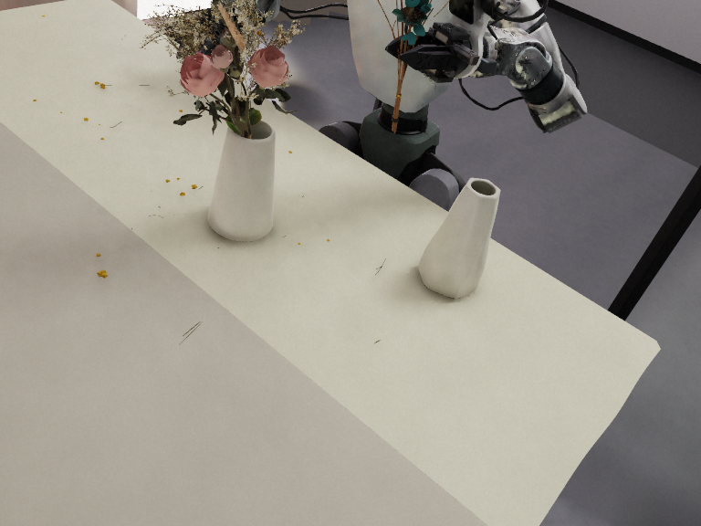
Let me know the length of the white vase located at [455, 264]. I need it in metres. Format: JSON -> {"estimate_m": 0.152}
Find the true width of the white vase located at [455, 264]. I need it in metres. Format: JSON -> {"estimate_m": 0.065}
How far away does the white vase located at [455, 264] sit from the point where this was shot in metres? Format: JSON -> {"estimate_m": 0.794}
